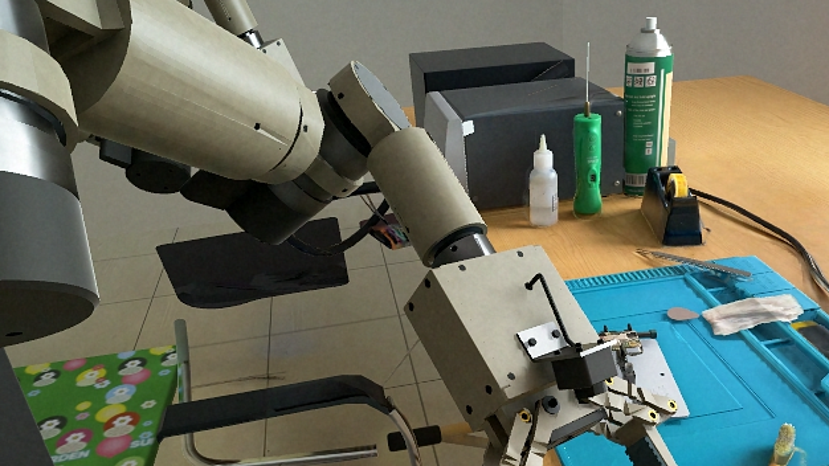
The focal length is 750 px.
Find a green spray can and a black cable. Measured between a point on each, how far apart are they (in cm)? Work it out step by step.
Green spray can: pixel (646, 70), depth ≈ 97.0 cm
Black cable: pixel (738, 208), depth ≈ 96.0 cm
Gap in the image plane ≈ 21.2 cm
Depth gap = 97.0 - 96.0 = 1.0 cm
Straight-line distance = √(gap in the image plane² + depth gap²) = √(21.2² + 1.0²) = 21.2 cm
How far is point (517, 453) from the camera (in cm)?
36.4
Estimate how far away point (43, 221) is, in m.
0.22
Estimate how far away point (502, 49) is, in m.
1.28
